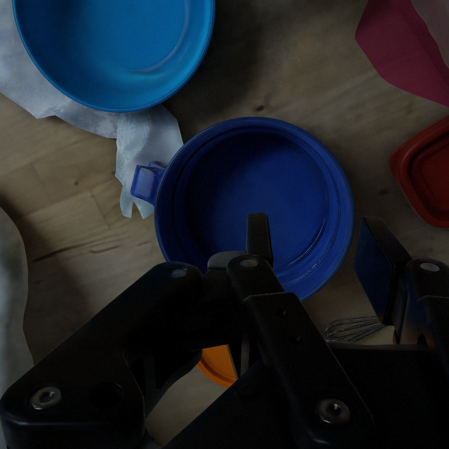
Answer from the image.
To point straight at the small metal whisk at pixel (325, 332), the robot's hand shifts in its camera picture down.
To point straight at the spot at pixel (198, 15), the robot's hand shifts in its camera picture up.
Lining my fingers up with the small metal whisk at pixel (325, 332) takes a sideways move of 4.1 centimeters to the right.
With respect to the fingers, the spot at pixel (61, 235) is located on the left.
The z-distance from the camera to the small metal whisk at pixel (325, 332) is 34.9 centimeters.
Looking through the camera, the spot at pixel (61, 235) is about 35.6 centimeters away.
